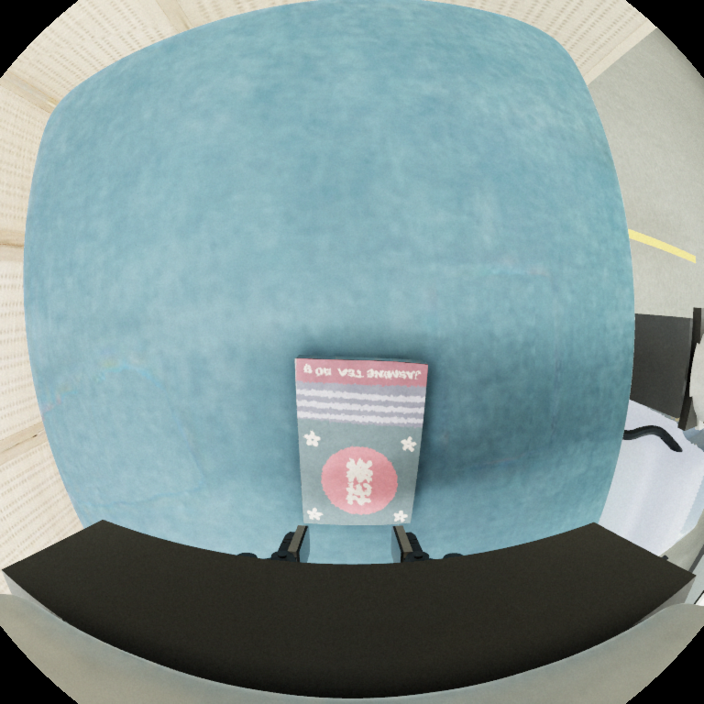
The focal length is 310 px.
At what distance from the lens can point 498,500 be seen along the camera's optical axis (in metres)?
0.254

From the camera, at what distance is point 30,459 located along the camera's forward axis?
470mm

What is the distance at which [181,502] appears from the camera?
25.4 cm

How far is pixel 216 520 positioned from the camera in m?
0.257

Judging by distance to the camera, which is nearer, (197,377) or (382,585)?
(382,585)

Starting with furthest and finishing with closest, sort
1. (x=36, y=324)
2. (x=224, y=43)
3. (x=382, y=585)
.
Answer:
(x=36, y=324) > (x=224, y=43) > (x=382, y=585)

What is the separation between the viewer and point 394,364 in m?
0.217

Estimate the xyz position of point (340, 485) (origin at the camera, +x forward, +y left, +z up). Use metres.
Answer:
(0.231, 0.009, -0.107)

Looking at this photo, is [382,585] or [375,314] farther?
[375,314]

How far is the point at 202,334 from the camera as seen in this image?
0.231 meters

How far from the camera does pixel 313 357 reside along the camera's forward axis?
220 millimetres

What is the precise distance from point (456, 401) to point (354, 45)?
1.147 feet

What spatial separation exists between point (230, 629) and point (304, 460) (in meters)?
0.216

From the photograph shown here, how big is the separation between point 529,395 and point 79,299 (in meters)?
0.446

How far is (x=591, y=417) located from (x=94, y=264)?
522mm

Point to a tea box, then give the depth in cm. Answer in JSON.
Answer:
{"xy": [353, 447], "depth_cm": 22.6}

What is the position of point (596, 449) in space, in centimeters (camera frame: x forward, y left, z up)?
(24.9, -26.6, -10.6)

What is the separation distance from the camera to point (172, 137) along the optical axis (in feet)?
0.669
